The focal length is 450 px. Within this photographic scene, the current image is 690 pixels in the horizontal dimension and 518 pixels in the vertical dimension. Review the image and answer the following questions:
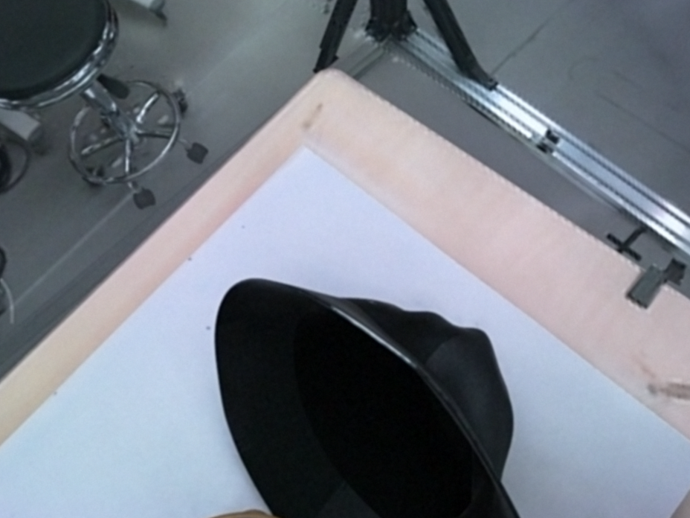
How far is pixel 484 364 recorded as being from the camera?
0.309 m

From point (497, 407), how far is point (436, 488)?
0.120 m

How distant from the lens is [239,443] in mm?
418

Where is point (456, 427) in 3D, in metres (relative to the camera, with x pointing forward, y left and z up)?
(0.405, -0.099, -0.150)

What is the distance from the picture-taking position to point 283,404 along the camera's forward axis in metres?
0.411

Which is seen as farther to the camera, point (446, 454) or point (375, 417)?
point (375, 417)

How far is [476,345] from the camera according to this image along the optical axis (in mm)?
313

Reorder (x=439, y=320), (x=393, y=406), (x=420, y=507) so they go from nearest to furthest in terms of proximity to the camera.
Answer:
(x=439, y=320), (x=420, y=507), (x=393, y=406)

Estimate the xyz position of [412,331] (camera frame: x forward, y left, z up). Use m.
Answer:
(0.309, -0.046, -0.050)

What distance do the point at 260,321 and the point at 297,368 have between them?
6.3 cm

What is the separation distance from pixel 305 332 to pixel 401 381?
11.4 cm

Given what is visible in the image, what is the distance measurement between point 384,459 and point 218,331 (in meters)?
0.189

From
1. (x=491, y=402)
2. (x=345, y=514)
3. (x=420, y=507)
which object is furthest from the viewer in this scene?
(x=345, y=514)

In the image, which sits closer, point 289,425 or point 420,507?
point 420,507

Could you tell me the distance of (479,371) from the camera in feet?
0.997

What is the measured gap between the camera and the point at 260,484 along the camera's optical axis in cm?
42.0

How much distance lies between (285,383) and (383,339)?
0.205 metres

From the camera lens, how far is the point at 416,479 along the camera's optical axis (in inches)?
15.35

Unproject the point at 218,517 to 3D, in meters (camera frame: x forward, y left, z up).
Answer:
(0.329, 0.092, -0.189)

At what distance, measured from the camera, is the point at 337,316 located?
1.327 feet

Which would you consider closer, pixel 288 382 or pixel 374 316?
pixel 374 316

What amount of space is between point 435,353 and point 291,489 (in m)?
0.220

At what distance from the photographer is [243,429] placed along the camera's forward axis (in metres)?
0.415
